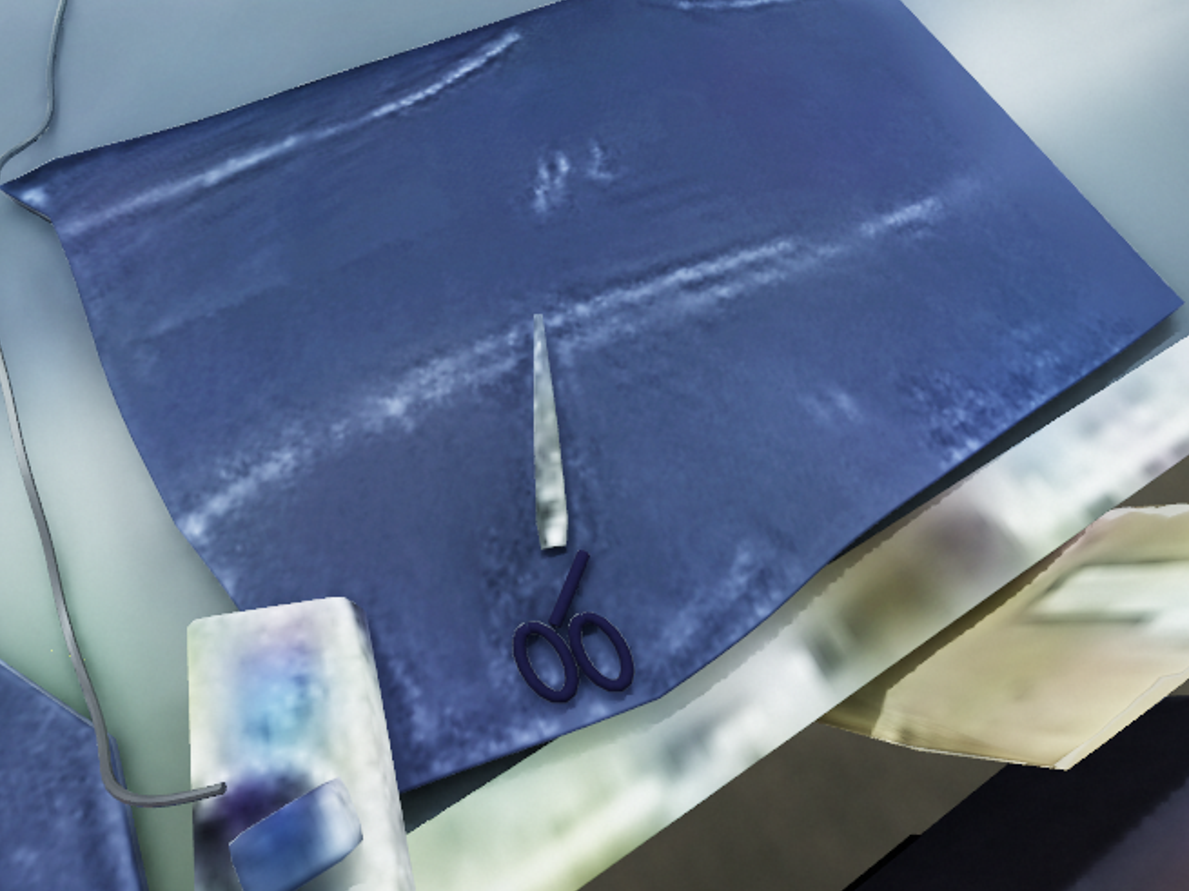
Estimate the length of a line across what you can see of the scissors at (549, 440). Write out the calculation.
Real size ≈ 15.4 cm
Opposite edges: (547, 350), (552, 547)
Size in pixels = √((552 - 547)² + (547 - 350)²) = 197 px
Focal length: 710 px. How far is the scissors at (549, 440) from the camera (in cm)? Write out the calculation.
Depth = focal length · real size / size in pixels = 710 · 15.4 / 197 = 55.5 cm
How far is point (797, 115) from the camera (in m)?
0.71
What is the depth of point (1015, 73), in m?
0.79
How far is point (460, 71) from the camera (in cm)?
69.6
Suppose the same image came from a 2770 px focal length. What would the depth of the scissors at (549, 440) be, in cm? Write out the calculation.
Depth = focal length · real size / size in pixels = 2770 · 15.4 / 197 = 216.5 cm
